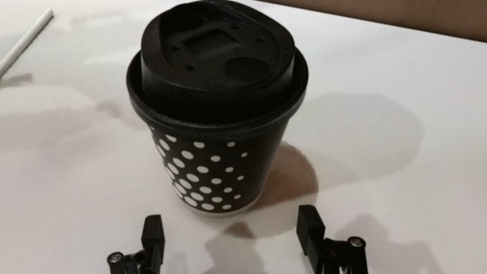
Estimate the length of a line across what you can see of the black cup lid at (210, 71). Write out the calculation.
Physical size ≈ 8.9 cm
Endpoints: (126, 71), (308, 71)
Size in pixels = 308 − 126 = 182 px
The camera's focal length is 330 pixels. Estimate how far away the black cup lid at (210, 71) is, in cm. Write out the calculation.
Depth = focal length × physical size ÷ size in pixels = 330 × 8.9 ÷ 182 = 16.1 cm
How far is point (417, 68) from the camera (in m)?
0.30
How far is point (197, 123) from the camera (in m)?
0.14
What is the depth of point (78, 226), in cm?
21.7
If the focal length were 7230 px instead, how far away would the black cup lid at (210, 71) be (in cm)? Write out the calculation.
Depth = focal length × physical size ÷ size in pixels = 7230 × 8.9 ÷ 182 = 353.6 cm
